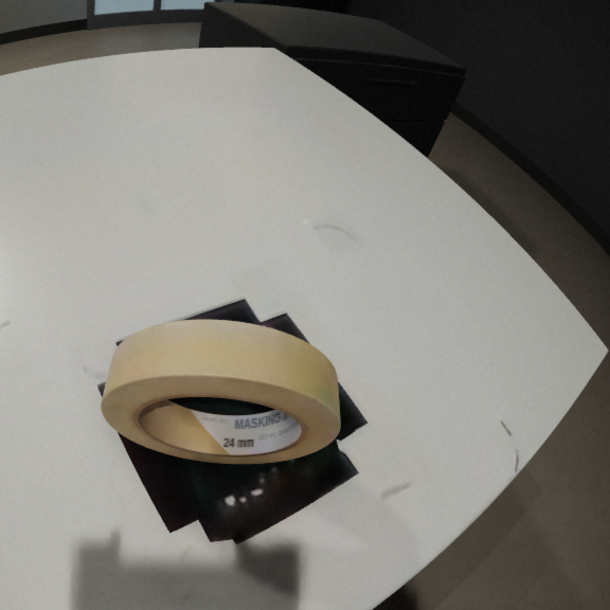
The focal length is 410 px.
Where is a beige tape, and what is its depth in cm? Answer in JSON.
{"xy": [288, 365], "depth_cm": 15.2}
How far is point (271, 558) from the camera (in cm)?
19.7
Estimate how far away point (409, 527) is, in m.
0.219
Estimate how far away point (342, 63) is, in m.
0.954
